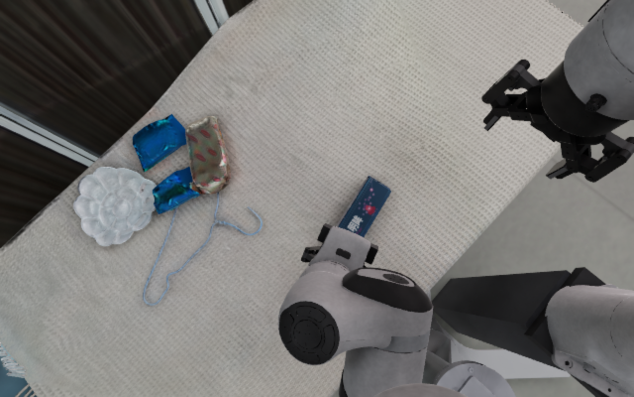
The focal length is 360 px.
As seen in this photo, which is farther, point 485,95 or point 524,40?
point 524,40

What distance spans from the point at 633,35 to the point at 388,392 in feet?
0.913

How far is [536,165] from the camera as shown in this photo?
0.772 meters

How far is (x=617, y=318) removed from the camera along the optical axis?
533mm

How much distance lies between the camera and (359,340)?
390 mm

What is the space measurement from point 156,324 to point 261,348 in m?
0.217

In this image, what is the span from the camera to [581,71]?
27.7cm

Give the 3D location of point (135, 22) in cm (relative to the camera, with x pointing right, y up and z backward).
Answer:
(-41.0, 39.6, -82.0)

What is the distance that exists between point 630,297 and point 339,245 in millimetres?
449

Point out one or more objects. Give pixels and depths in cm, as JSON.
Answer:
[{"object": "blue packet", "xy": [160, 145], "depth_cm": 78.8}, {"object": "blue glasses case", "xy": [367, 200], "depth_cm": 72.8}, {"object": "gold snack packet", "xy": [213, 179], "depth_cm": 75.3}, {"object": "white flower shaped tray", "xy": [114, 205], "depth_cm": 77.9}]

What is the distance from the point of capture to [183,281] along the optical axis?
29.24 inches

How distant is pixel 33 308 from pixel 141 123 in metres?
0.440

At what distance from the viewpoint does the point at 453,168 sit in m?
0.776

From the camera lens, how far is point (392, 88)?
826mm

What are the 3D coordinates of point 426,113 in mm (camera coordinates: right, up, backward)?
(243, 188, -808)

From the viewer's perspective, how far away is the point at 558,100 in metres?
0.317

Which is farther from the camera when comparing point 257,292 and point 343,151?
point 343,151

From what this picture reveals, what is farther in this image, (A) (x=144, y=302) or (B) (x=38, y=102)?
(B) (x=38, y=102)
